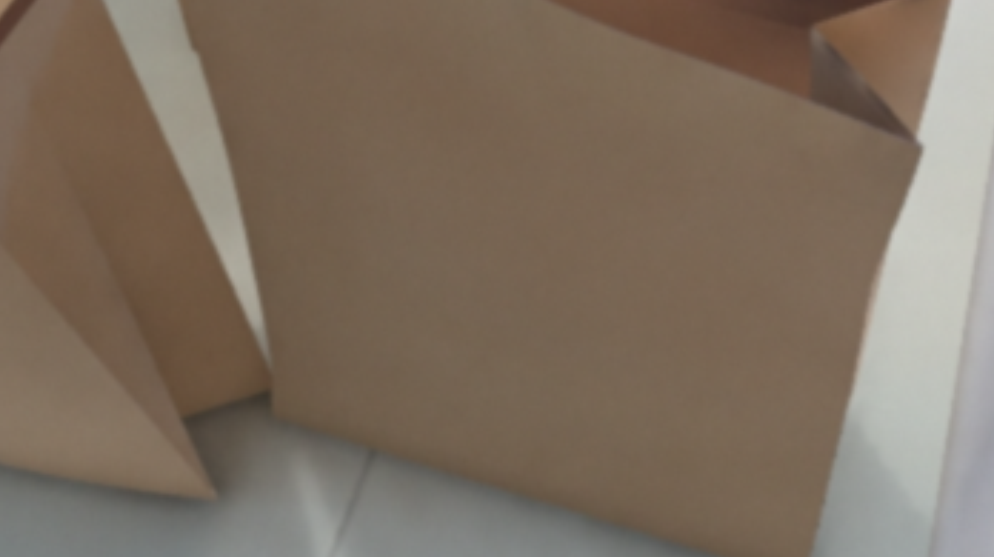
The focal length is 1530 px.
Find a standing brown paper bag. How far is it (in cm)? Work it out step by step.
Location: (658, 247)
Opposite edges: (214, 111), (879, 281)
Span in the image = sqrt((879 - 214)^2 + (281 - 111)^2) = 686 px
Real span: about 20.9 cm
Distance from the camera = focal length * real span / span in the image = 1530 * 20.9 / 686 = 46.6 cm
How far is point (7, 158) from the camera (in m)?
0.390
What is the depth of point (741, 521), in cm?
55.1
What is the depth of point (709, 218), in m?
0.430
